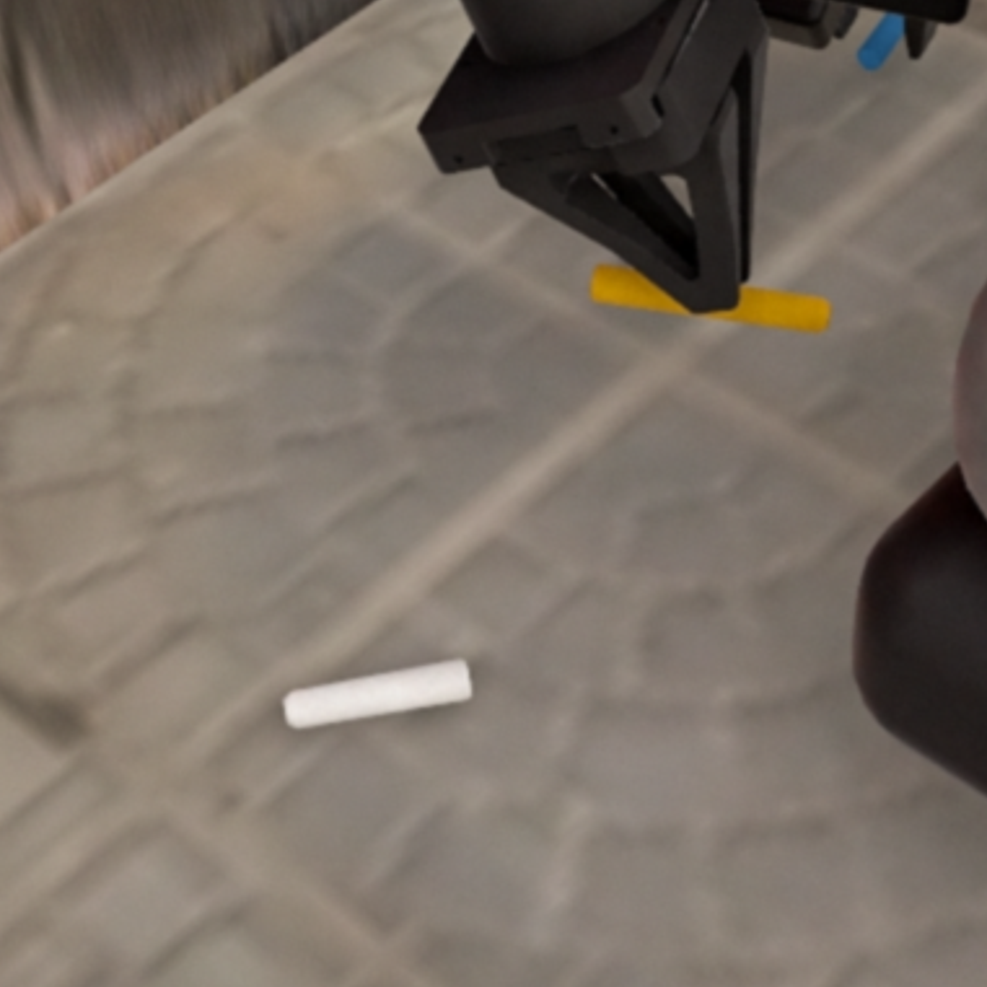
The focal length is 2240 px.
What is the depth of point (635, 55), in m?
0.551
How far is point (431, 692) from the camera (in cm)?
59.9
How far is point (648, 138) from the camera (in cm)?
55.4
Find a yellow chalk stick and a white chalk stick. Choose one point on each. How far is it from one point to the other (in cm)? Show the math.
Yellow chalk stick: pixel (768, 306), depth ~ 63.3 cm
White chalk stick: pixel (384, 698), depth ~ 59.9 cm
Gap across the image ~ 15.2 cm
Depth gap = 63.3 - 59.9 = 3.4 cm
Straight-line distance = sqrt(gap across the image**2 + depth gap**2) = sqrt(15.2**2 + 3.4**2) = 15.6 cm
